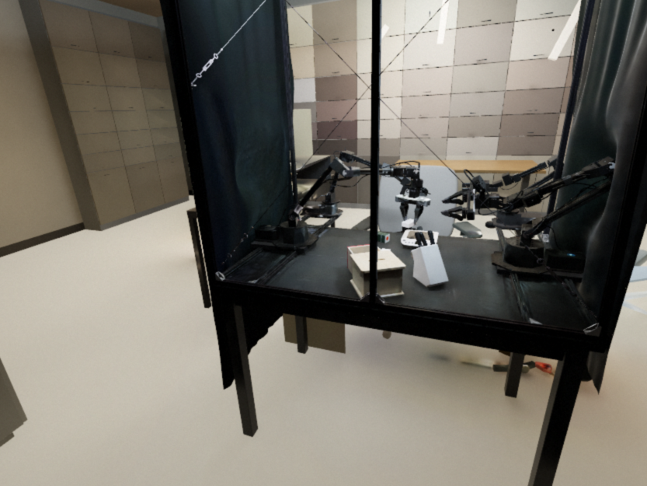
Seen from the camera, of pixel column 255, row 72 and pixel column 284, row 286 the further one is pixel column 255, row 72.
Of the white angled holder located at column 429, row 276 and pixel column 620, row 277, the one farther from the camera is the white angled holder located at column 429, row 276.
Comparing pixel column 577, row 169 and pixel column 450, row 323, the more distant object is pixel column 577, row 169.
